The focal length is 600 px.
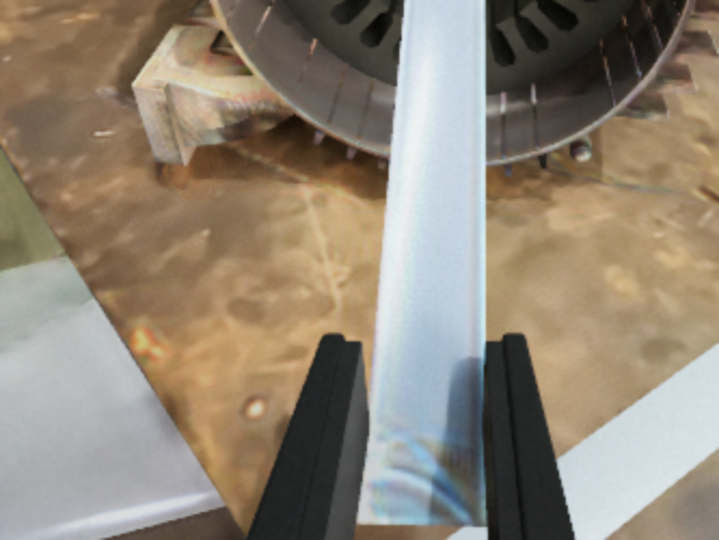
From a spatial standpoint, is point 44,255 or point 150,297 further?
point 44,255

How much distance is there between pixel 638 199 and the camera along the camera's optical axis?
223 millimetres

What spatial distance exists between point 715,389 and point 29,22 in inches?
14.05

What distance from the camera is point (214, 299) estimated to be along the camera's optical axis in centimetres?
22.6

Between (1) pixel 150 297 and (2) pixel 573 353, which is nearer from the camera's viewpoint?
(2) pixel 573 353

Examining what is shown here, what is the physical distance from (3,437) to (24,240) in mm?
449

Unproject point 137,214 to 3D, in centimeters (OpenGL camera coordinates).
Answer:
(-8.4, 2.3, -25.1)

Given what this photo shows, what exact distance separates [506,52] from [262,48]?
9.1cm

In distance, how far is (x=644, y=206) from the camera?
22.1 cm

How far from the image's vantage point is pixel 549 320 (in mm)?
203

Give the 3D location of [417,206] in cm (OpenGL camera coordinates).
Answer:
(1.4, 1.5, -13.8)

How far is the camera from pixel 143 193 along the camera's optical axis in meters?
0.26

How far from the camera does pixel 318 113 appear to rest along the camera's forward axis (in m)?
0.20

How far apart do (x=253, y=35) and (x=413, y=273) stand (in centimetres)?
10.5

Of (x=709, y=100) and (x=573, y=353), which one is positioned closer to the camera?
(x=573, y=353)

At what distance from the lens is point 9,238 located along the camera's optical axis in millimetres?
1493

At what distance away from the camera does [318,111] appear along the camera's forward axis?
8.08 inches
